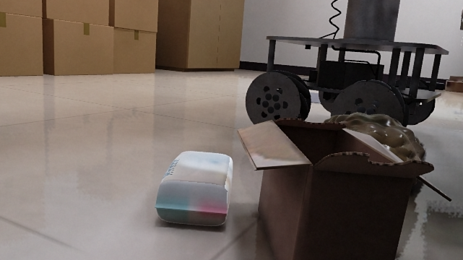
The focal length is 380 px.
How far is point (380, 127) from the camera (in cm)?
72.2
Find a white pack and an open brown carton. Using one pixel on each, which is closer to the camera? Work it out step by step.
White pack: at (208, 182), depth ≈ 51.8 cm
Open brown carton: at (320, 240), depth ≈ 38.1 cm
Comparison: 38.1 < 51.8
Closer to the camera: open brown carton
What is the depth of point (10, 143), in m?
0.862
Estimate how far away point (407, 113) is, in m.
0.928
